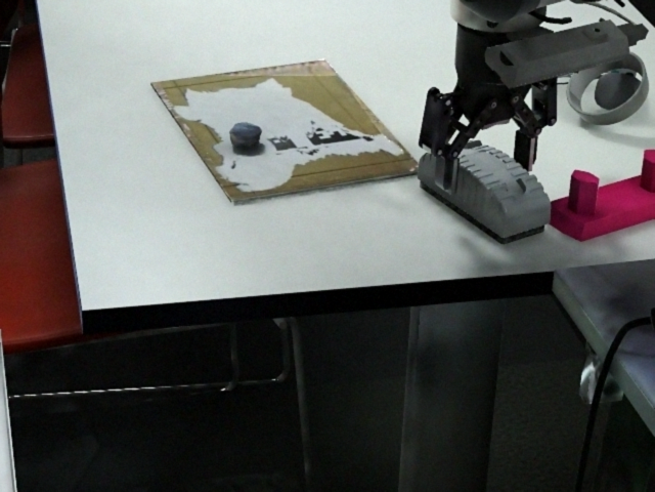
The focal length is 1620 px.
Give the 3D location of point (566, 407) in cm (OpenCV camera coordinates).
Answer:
(37.8, 25.5, 256.1)

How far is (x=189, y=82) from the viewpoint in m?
1.81

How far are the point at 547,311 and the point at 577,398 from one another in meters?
0.26

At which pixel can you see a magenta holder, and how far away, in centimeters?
[585,218], 154.5 centimeters

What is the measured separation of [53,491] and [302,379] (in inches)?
20.20

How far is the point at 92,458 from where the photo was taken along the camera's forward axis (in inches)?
94.81

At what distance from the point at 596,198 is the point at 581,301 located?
0.17 meters

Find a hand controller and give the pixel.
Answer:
[618,78]

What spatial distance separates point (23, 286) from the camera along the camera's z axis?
2.04 m

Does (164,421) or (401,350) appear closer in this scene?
(164,421)

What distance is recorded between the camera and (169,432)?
8.107 ft

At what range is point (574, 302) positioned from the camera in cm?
141.4

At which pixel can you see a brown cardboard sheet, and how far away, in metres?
(342, 140), 1.699 metres

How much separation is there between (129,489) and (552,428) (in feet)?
2.16

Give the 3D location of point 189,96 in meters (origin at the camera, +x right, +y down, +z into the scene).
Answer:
(-0.152, -0.164, 1.782)

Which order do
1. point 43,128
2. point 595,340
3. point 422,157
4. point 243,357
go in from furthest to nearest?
point 243,357, point 43,128, point 422,157, point 595,340

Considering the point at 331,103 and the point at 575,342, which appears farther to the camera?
the point at 575,342

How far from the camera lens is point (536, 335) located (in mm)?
2738

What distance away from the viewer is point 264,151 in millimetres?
1674

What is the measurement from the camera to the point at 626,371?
131.9 centimetres
